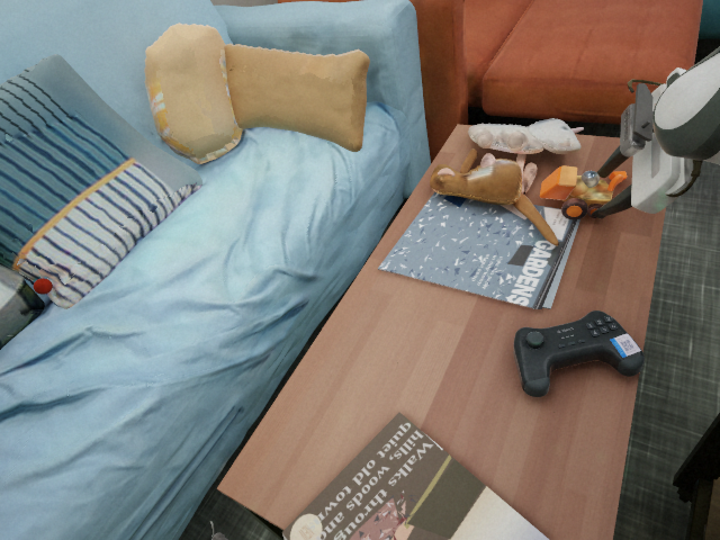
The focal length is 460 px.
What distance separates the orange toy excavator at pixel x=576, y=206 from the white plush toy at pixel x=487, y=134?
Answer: about 241 mm
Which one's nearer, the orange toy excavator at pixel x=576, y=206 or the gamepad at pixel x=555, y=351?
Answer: the gamepad
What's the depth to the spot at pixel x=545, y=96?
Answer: about 1313 mm
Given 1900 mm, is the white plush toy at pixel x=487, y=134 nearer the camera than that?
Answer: yes
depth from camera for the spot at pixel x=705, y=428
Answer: about 975 mm
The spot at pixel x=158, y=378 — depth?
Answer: about 798 mm
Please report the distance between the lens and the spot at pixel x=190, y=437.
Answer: about 862 mm
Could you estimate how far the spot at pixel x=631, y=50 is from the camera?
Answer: about 1265 mm
